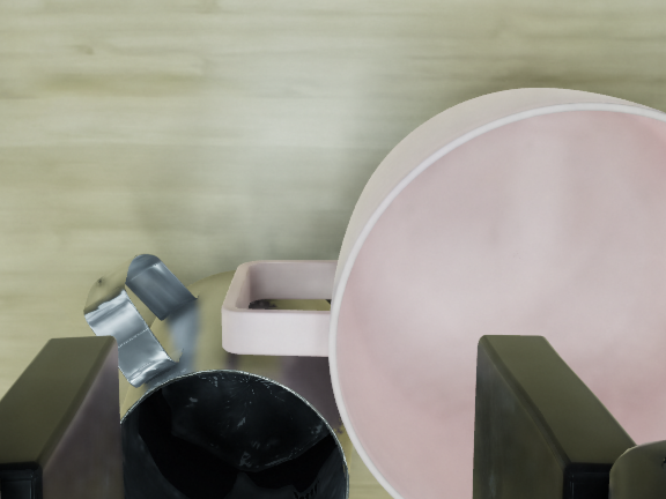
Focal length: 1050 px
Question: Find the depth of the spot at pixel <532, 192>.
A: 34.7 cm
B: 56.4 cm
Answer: A

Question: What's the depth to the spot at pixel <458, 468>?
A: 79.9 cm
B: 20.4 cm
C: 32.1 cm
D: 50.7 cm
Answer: C

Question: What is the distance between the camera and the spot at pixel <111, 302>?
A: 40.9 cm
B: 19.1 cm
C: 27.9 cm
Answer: C

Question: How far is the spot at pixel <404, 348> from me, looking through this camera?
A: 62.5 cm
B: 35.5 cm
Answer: B

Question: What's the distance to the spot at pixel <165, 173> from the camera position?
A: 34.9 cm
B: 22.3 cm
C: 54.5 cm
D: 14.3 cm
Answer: A

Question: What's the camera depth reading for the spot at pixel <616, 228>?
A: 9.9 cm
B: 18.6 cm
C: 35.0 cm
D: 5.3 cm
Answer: C

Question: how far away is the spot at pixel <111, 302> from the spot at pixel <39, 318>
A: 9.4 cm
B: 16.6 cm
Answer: A

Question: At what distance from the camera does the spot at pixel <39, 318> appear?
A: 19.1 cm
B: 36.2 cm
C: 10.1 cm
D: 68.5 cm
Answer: B

